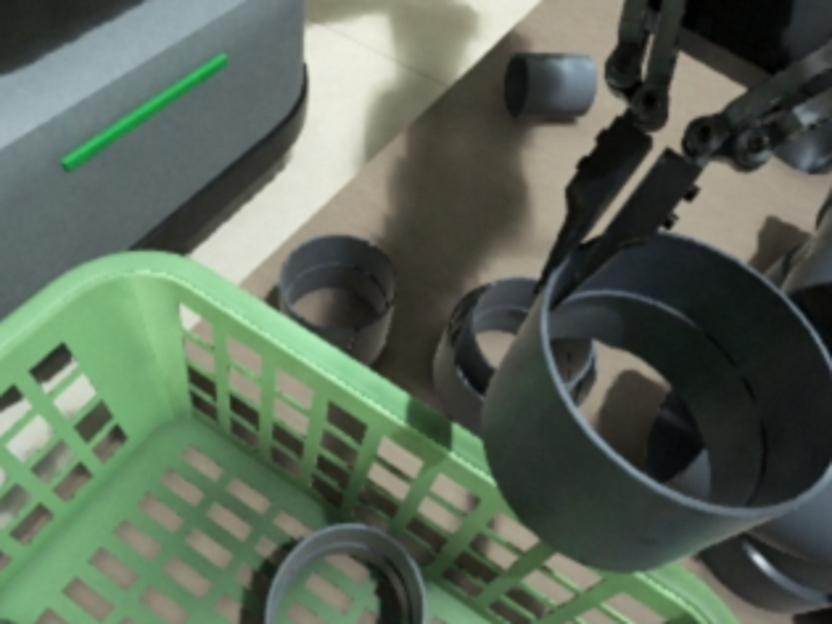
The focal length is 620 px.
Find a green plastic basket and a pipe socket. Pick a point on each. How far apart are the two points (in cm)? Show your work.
Green plastic basket: at (138, 363), depth ≈ 32.6 cm
Pipe socket: at (698, 289), depth ≈ 22.2 cm
Difference across the image ≈ 25.4 cm
Depth difference = 32.6 − 22.2 = 10.4 cm
Total distance = √(difference across the image² + depth difference²) = √(25.4² + 10.4²) = 27.4 cm
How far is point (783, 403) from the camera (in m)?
0.203
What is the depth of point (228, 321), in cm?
28.0
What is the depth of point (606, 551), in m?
0.191
